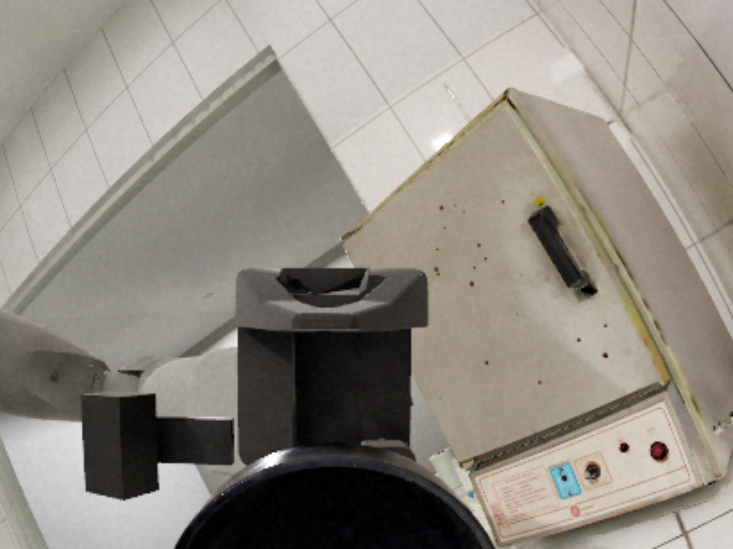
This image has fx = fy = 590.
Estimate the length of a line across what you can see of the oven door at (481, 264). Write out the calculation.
True span: about 37.0 cm
Edge pixels: (430, 168), (568, 426)
Apparent span = sqrt((568 - 430)^2 + (426 - 168)^2) = 293 px
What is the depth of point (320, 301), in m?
0.194
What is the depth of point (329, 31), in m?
1.293
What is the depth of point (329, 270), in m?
0.203
